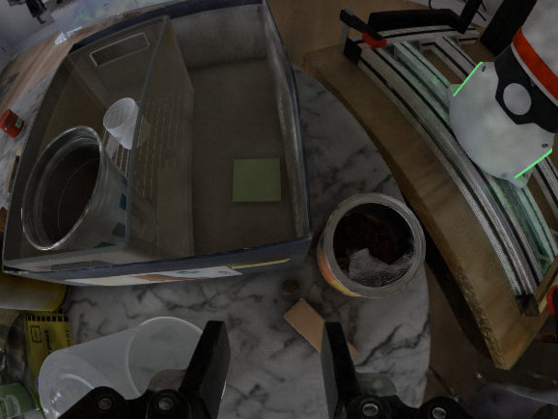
Estimate the real-world distance between pixel x=3, y=179 and the green sticky note located at x=250, y=180.
20.1 inches
Need depth of the open can located at x=380, y=260 from the camera.
9.0 inches
how far behind pixel x=351, y=367, depth-wise, is the green sticky note located at x=250, y=180?
8.1 inches
Pixel x=216, y=13 closer than 18 inches to the lens?
yes
I need the depth offset of pixel x=228, y=102 relative to pixel x=378, y=371, please.
4.1 inches
